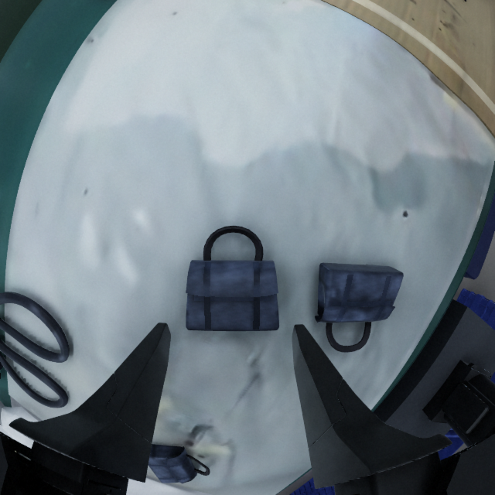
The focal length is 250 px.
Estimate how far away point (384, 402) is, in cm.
17.6
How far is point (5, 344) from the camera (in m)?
0.13
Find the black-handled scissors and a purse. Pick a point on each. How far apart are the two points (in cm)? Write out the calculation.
Black-handled scissors: at (53, 325), depth ≈ 12.4 cm
Purse: at (247, 286), depth ≈ 11.5 cm
Offset in the image plane ≈ 12.8 cm
Depth offset = 12.4 - 11.5 = 0.9 cm
Distance = sqrt(offset in the image plane^2 + depth offset^2) = sqrt(12.8^2 + 0.9^2) = 12.8 cm
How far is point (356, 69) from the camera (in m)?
0.11
